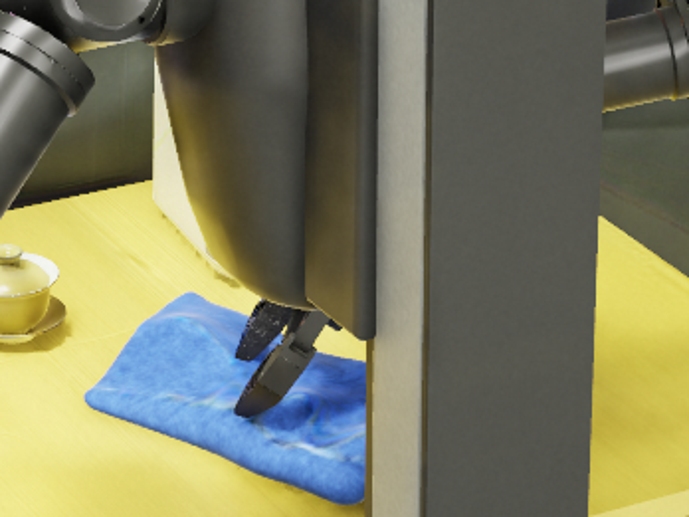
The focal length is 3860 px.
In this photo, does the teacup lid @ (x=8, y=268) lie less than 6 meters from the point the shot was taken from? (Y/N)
Y
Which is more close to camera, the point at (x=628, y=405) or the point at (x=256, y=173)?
The point at (x=256, y=173), I think.
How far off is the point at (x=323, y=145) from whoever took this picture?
2.80 meters or so.
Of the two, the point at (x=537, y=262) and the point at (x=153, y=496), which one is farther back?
the point at (x=153, y=496)
